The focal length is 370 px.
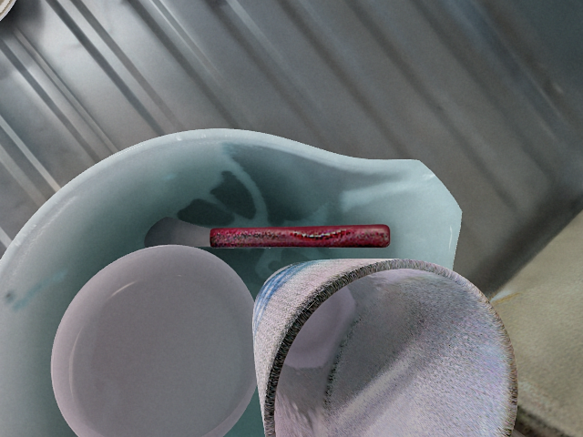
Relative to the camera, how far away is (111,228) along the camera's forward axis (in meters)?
0.221

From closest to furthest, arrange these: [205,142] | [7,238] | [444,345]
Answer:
[444,345] < [205,142] < [7,238]

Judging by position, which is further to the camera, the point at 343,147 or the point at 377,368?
the point at 343,147

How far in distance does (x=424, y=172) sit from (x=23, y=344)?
0.215 m

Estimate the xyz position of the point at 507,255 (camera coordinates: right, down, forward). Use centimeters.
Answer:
(16.1, 2.7, 27.3)

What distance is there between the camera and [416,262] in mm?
116

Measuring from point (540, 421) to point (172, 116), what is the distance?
0.872 feet

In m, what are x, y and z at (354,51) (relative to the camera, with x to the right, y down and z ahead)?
(0.047, -0.124, 0.272)

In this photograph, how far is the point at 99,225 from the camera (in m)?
0.209

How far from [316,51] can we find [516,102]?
0.163 metres

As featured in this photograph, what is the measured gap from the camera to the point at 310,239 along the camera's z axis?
0.194 metres

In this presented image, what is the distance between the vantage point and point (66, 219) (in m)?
0.177

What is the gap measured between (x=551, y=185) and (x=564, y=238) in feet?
0.153

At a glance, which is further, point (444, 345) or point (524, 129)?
point (524, 129)

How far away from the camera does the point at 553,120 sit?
285mm

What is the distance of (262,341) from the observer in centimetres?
13.4

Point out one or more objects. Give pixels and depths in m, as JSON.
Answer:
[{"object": "red handled cutlery", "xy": [320, 238], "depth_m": 0.192}]

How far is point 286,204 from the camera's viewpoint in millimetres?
244
